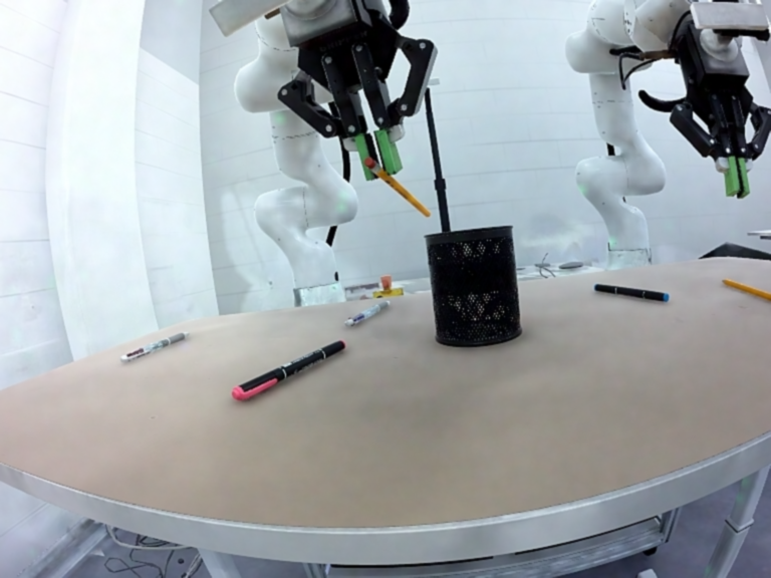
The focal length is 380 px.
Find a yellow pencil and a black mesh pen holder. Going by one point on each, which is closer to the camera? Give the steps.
Yellow pencil: at (371, 163), depth ≈ 26.6 cm
Black mesh pen holder: at (484, 267), depth ≈ 30.3 cm
Comparison: 26.6 < 30.3
Closer: yellow pencil
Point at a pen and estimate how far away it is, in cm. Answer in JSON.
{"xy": [125, 358], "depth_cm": 38.9}
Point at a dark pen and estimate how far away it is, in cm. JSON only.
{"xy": [650, 296], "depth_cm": 36.2}
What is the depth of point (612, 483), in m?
0.109
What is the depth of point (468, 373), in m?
0.253
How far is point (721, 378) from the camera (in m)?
0.155
